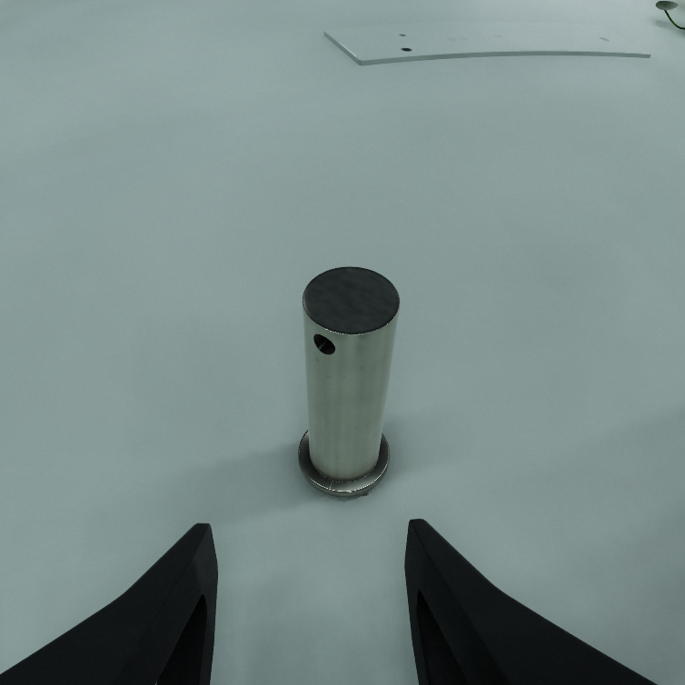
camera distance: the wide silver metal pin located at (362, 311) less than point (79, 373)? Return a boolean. True
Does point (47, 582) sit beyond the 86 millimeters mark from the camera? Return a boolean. True
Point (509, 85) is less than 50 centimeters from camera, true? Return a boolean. True
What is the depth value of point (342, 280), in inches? 5 inches
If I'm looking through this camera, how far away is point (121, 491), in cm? 15 centimeters
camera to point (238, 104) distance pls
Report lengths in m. 0.31 meters
